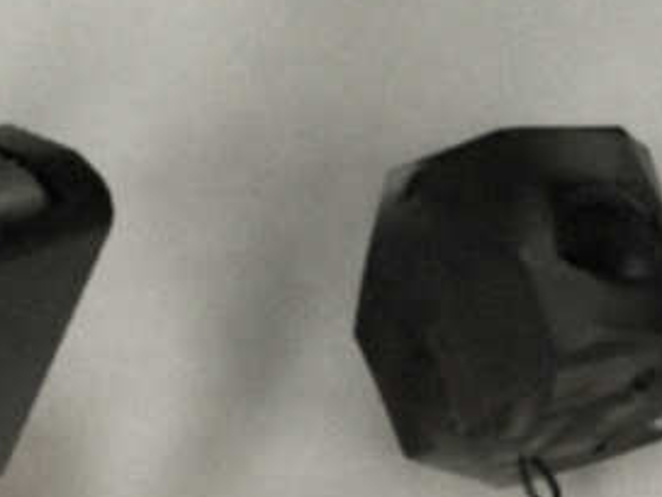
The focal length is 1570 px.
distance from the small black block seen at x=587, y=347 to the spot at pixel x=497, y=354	0.016 m
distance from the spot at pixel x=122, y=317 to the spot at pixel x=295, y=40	0.088 m
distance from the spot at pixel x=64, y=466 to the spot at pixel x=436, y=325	0.093 m
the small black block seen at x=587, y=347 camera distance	0.275 m
